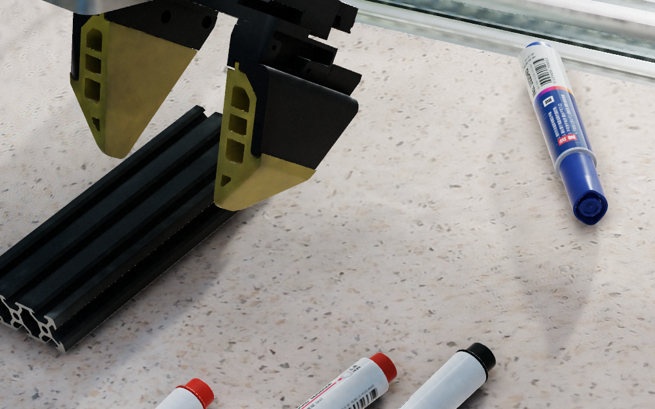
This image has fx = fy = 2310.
So how far away from us is the black aluminium profile bar at pixel (x=84, y=250) in this picture? Round it. Reply in plain English.

Estimated at 103 cm.

How far away from the viewer does point (x=391, y=247) sit? Round it. Reply in plain English.

102 cm from the camera.

Checking: how far is the blue marker pen at pixel (x=545, y=98) from point (x=578, y=99)? Round it. Reply in plain English.

Looks like 3 cm.

Point (x=272, y=81) and the black aluminium profile bar at pixel (x=84, y=250): distance? Round it. Reply in plain English.

About 15 cm apart.

I need the actual distance from point (x=391, y=247) to point (x=452, y=114), not the on-screen one. Round it. Reply in plain English.

That's roughly 10 cm.

Point (x=452, y=114) and point (x=272, y=81): which of them is farther from the lens? Reply in plain English.

Point (x=452, y=114), by depth.

Q: distance between point (x=31, y=257) and point (x=473, y=15)? Round it. Reply in plain English.

29 cm

How far away does the blue marker pen at pixel (x=545, y=98) sit from the point where this was shot? Round it. Reply in plain English.

Looks like 105 cm.

